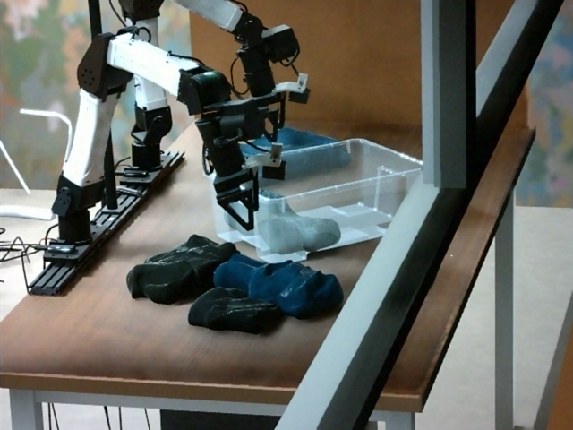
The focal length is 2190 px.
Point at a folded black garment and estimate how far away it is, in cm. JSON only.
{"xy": [209, 254], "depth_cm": 408.1}
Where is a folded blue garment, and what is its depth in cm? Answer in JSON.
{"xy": [277, 286], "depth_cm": 394.6}
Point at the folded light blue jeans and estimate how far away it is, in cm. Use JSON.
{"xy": [325, 238], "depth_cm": 422.6}
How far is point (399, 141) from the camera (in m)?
4.981
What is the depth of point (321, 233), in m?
4.224
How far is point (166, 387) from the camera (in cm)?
364.4
